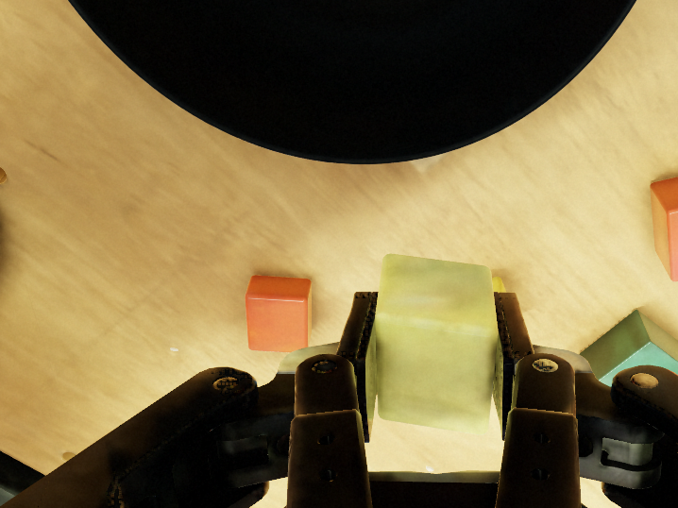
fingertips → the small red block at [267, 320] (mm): 148
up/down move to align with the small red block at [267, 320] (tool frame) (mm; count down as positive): 55
